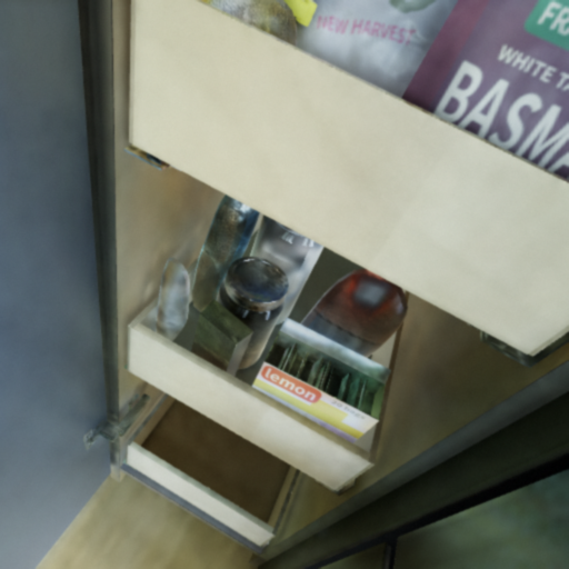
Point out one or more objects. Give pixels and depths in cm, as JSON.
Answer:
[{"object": "drawer", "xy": [482, 221], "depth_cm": 21.3}]

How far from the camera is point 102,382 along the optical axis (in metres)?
0.515

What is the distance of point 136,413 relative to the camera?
2.014 feet

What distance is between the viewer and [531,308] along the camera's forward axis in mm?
232

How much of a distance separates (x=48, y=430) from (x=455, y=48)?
1.766ft

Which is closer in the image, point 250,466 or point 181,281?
point 181,281

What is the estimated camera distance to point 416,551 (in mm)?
318

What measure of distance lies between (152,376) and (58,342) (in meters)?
0.146

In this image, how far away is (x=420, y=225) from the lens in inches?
8.97

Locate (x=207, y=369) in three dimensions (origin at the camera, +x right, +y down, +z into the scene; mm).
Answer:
(-90, 99, 430)

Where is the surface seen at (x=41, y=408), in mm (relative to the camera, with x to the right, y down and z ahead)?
(-265, 135, 402)

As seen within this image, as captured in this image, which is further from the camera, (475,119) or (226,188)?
(226,188)

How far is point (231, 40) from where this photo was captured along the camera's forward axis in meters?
0.207

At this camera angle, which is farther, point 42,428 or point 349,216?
point 42,428

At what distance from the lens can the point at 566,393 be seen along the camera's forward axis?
0.254m

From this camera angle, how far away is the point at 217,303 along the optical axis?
0.438 meters

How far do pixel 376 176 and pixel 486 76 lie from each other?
7.2 centimetres

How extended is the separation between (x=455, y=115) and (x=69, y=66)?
23.2 cm
